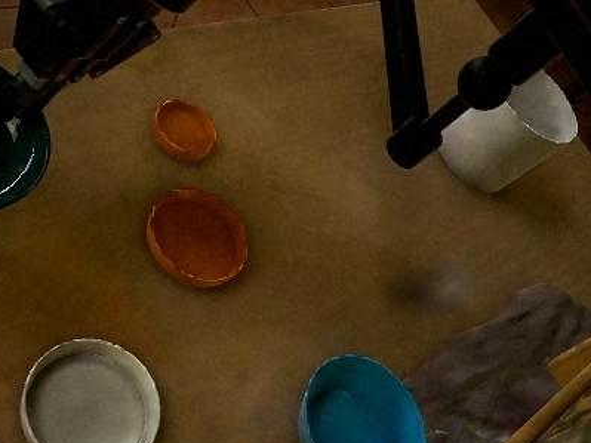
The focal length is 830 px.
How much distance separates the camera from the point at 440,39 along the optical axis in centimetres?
109.0

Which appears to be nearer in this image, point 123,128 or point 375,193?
point 123,128

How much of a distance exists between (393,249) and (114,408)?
0.345 metres

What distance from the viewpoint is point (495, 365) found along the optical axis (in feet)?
2.493

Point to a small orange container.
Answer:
(196,131)

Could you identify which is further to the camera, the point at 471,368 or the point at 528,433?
the point at 471,368

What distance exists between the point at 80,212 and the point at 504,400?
0.408 meters

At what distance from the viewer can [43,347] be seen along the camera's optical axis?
57.5 cm

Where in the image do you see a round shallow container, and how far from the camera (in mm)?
[94,408], 568 mm

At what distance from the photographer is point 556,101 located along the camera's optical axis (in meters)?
0.957

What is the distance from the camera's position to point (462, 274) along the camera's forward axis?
0.859 metres

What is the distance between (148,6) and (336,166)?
34.6cm

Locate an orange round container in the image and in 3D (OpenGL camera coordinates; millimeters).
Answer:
[211,242], at (-71, -17, -698)

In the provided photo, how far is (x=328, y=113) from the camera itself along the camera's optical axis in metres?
0.879

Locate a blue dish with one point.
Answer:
(366,406)

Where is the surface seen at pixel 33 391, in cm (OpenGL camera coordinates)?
(-17.3, -11.2, -55.2)

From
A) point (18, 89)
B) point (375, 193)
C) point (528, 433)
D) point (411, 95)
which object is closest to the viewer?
point (528, 433)

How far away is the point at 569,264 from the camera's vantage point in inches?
38.39

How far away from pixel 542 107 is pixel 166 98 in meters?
0.460

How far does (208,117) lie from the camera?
760mm

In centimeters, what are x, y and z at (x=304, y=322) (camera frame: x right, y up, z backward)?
(0.8, -8.6, -71.1)
